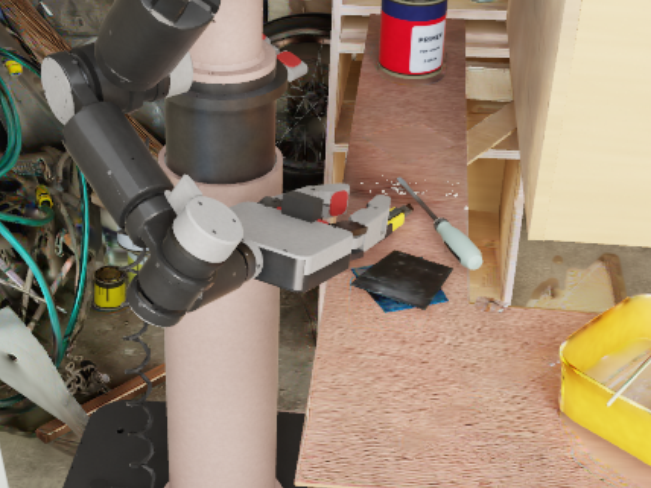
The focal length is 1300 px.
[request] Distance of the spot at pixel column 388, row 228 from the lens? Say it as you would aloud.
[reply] one hundred sixty-three centimetres
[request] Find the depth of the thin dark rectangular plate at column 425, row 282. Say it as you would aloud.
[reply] one hundred fifty-four centimetres
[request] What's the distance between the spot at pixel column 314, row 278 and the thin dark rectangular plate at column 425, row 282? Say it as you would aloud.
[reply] twenty-two centimetres
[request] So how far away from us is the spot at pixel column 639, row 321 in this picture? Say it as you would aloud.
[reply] one hundred forty-two centimetres
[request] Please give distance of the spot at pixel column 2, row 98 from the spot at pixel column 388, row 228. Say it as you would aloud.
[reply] one hundred thirteen centimetres
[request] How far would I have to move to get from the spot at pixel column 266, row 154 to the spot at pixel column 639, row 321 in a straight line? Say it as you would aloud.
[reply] fifty centimetres
